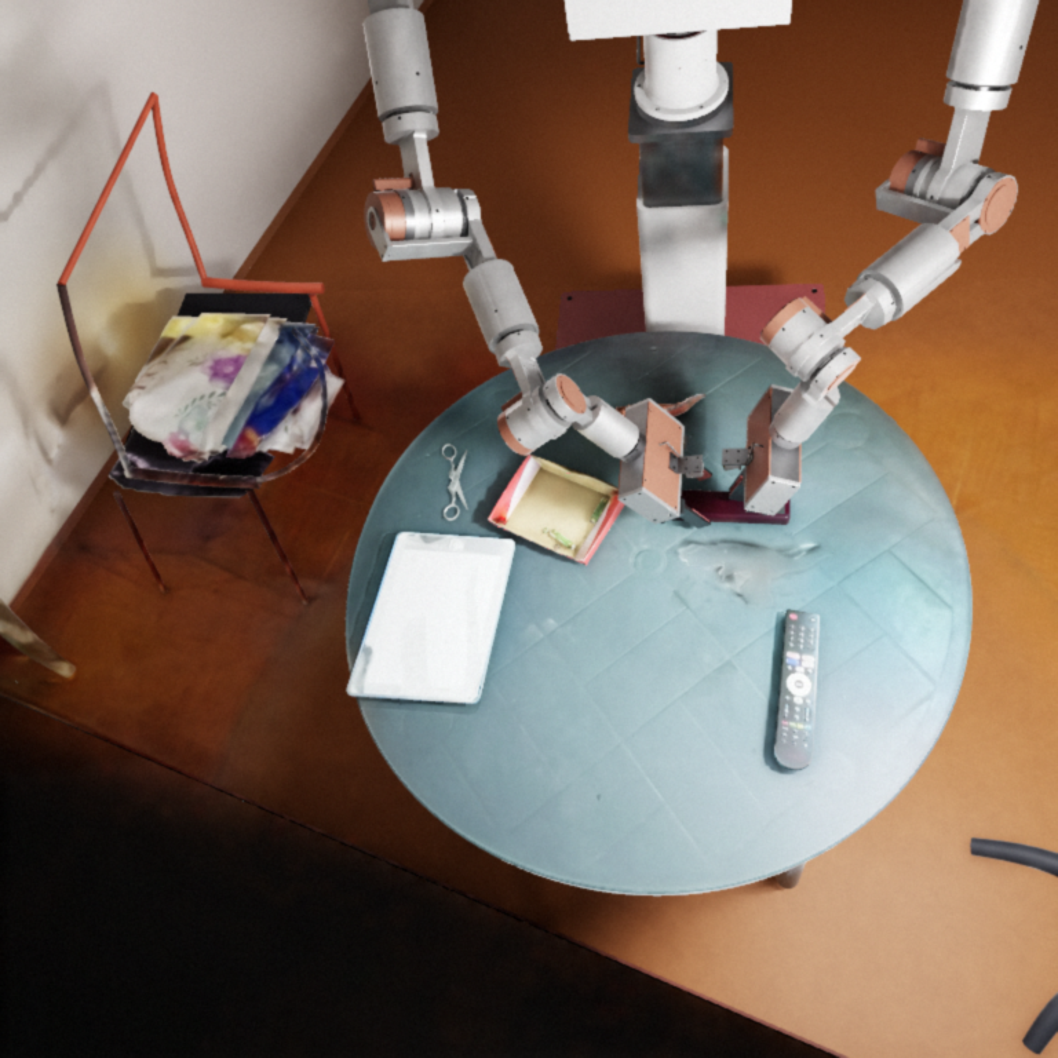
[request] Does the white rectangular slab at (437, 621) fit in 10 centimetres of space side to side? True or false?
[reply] false
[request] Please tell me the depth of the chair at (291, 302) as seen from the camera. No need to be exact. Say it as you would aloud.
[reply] two hundred thirty-eight centimetres
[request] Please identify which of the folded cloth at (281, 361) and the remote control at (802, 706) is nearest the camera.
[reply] the remote control
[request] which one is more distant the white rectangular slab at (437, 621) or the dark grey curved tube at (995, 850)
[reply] the dark grey curved tube
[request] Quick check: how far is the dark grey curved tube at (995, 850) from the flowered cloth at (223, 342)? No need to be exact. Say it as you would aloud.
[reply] one hundred eighty centimetres
